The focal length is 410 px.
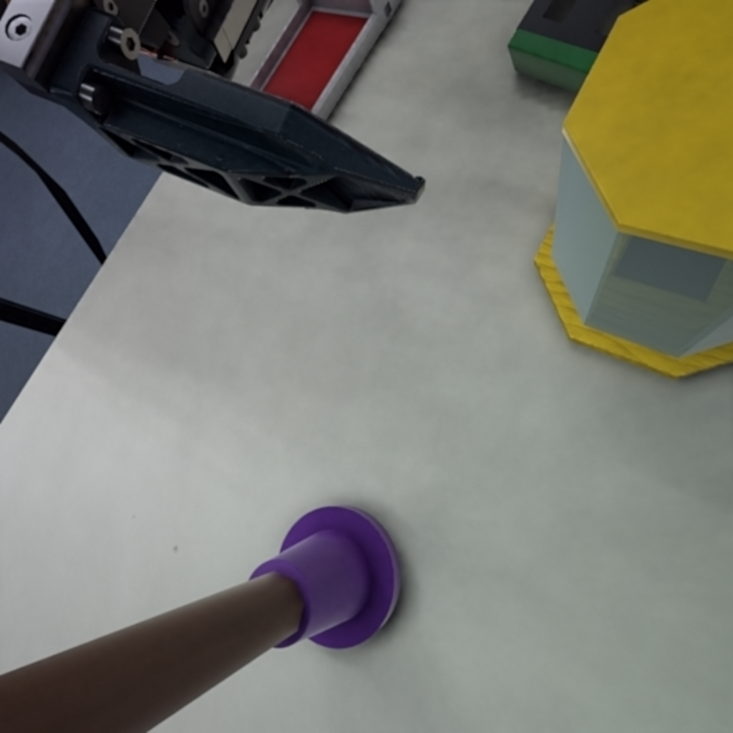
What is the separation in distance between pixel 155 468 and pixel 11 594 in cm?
10.8

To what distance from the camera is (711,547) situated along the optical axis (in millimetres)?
117

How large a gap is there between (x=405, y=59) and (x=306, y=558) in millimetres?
226

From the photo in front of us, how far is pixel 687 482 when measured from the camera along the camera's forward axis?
0.123 metres

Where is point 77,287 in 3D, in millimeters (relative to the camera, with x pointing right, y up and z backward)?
(-1131, 310, -1606)

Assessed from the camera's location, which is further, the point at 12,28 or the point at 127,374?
the point at 127,374

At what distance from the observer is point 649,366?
129 millimetres

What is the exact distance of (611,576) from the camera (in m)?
0.124

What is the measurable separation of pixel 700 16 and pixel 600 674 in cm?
16.6

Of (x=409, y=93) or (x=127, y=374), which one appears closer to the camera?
(x=409, y=93)

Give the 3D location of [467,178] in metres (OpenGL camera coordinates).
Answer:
(0.043, 0.080, -0.174)

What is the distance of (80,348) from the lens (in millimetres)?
238

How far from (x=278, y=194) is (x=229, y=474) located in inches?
5.05

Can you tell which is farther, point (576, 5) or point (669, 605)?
point (576, 5)

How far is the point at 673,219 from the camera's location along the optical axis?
78 mm

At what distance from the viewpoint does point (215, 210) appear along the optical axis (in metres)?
0.225

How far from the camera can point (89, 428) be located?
0.220 m
